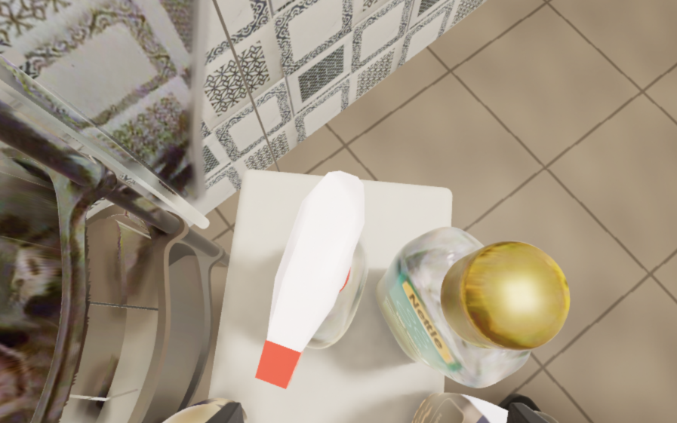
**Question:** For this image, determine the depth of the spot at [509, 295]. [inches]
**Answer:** 6.2 inches

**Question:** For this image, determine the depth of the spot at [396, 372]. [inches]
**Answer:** 14.7 inches

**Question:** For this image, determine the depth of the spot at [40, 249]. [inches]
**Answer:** 15.1 inches

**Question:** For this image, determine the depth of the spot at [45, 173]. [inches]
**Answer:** 16.5 inches

